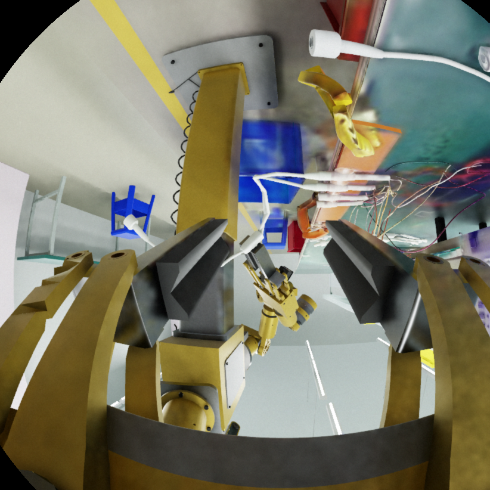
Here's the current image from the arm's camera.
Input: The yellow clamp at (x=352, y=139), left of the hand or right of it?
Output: right
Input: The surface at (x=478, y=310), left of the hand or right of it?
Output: right
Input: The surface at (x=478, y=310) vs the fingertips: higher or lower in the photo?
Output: lower
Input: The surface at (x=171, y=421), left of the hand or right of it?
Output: left
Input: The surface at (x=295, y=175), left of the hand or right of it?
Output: right
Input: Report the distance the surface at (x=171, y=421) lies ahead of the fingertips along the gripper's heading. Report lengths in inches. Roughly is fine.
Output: about 2 inches
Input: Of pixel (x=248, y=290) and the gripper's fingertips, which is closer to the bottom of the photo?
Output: pixel (x=248, y=290)
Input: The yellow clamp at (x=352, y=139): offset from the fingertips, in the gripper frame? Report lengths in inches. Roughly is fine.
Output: right 2 inches / up 3 inches / forward 2 inches
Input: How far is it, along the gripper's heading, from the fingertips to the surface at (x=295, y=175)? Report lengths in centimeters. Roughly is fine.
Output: about 17 centimeters
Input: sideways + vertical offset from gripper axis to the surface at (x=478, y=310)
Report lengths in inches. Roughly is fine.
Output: right 11 inches / down 4 inches
